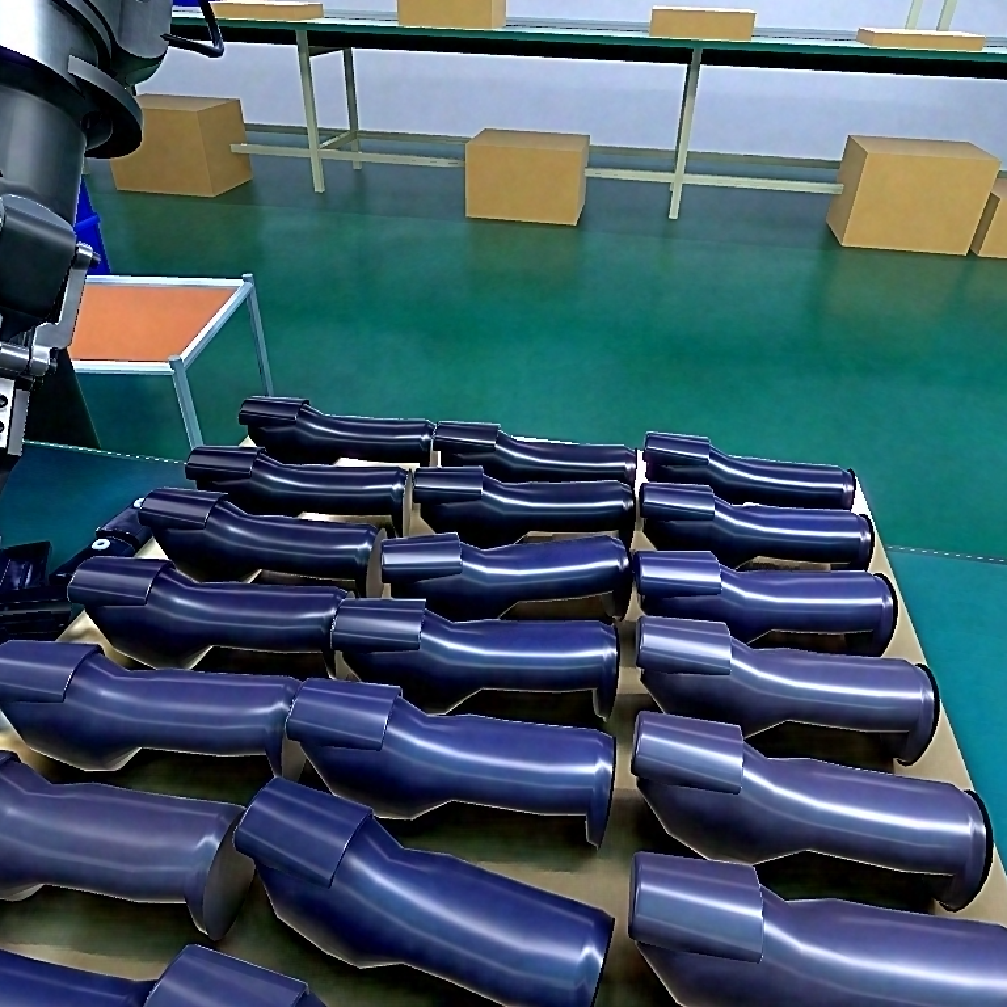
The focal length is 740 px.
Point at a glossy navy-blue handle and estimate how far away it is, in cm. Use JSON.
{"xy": [508, 943], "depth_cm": 16.3}
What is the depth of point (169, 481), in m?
0.368
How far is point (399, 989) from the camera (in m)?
0.185
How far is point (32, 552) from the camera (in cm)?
31.2
